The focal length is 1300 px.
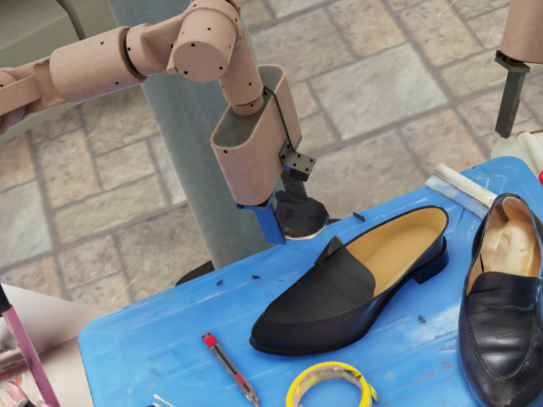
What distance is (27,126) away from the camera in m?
2.812

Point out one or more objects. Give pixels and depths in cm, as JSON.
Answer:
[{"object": "black leather loafer", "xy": [496, 351], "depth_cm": 146.5}, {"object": "black shoe", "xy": [361, 279], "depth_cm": 157.7}, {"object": "metal ruler", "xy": [470, 196], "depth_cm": 172.1}, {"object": "yellow tape roll", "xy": [319, 371], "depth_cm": 154.8}]

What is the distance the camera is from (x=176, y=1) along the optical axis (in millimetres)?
1756

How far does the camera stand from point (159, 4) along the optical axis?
1.755 m

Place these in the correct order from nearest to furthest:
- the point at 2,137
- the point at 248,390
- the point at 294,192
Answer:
the point at 248,390 → the point at 294,192 → the point at 2,137

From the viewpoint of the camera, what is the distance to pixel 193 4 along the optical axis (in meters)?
1.405

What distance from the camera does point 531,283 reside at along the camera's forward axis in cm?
149.2

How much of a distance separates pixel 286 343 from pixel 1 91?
0.456 meters

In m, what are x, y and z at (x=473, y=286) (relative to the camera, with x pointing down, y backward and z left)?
(0.098, -1.527, -0.238)

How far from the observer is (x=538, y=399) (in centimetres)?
144.2

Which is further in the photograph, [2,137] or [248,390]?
[2,137]

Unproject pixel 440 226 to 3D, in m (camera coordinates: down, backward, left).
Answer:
(0.028, -1.632, -0.212)

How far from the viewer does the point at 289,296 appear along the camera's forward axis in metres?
1.597

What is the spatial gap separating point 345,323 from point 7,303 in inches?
20.74

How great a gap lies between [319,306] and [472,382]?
21.5 centimetres

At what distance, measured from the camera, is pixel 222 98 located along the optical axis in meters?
1.877

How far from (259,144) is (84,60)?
0.223 metres

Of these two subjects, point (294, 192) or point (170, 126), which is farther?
point (170, 126)
